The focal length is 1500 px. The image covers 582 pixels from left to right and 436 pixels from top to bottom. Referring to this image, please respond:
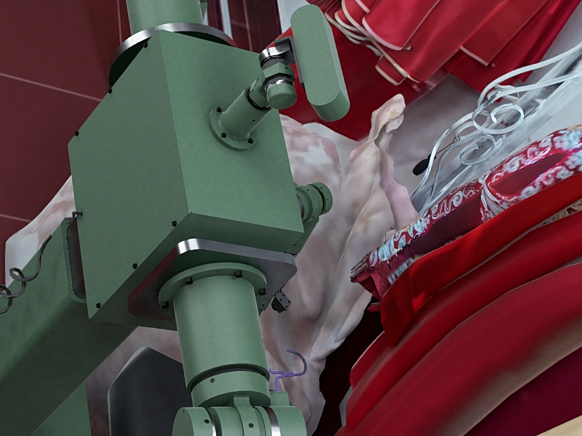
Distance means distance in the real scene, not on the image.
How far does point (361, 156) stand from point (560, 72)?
414 mm

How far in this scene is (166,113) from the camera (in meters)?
1.97

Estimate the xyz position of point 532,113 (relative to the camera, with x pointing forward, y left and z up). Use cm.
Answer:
(269.6, -43.5, 18.8)

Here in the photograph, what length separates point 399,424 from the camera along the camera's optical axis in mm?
2453

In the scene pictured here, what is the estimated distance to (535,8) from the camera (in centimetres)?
296.5

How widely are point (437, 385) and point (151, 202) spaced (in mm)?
676

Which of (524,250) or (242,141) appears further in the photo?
(524,250)

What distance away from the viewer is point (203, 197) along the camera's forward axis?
190.3 centimetres

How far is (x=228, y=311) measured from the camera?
189.9 centimetres

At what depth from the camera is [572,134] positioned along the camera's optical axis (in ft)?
7.45

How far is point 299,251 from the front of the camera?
8.264ft

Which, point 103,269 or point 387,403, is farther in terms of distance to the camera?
point 387,403

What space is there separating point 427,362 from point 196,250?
664 mm

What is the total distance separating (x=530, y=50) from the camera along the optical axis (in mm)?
3031

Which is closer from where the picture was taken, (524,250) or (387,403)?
(524,250)

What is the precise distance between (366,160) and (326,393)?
1.743 feet

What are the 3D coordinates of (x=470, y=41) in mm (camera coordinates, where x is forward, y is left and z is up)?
(3011, -361, 354)

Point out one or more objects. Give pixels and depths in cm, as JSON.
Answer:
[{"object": "white rack", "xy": [552, 84], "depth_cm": 269.6}]
